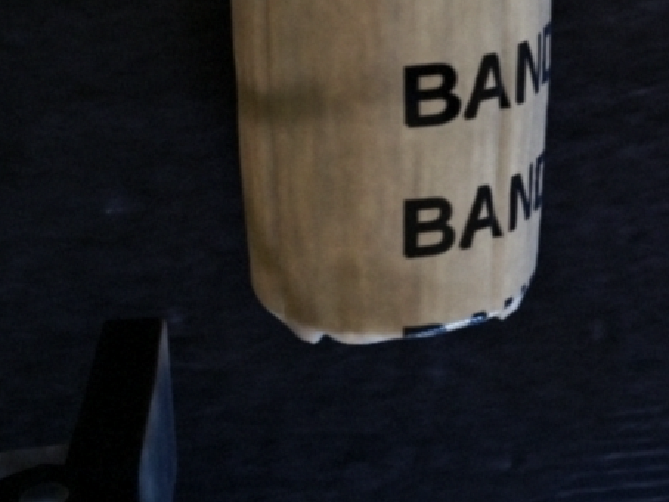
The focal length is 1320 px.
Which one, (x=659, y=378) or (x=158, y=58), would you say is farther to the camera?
(x=659, y=378)

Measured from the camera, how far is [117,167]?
9.61 inches

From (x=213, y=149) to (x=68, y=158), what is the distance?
0.088ft

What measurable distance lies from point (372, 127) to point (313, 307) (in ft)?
0.11

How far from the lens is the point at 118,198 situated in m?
0.25

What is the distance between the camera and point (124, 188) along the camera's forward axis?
24.6 centimetres

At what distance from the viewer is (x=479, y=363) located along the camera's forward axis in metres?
0.26

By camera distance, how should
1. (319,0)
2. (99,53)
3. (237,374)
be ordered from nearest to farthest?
(319,0) → (99,53) → (237,374)

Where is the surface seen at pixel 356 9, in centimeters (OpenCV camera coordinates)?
(0.3, -3.4, 18.7)

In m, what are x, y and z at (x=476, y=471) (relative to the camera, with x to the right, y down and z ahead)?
(0.029, 0.046, 0.274)

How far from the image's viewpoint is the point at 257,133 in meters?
0.21

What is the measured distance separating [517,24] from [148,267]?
93mm

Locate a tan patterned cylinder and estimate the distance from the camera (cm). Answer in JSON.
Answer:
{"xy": [423, 139], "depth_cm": 19.5}

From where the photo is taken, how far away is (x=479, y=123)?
197mm

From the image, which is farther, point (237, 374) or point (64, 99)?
point (237, 374)

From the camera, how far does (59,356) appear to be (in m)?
0.26

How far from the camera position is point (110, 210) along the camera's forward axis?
0.25 metres
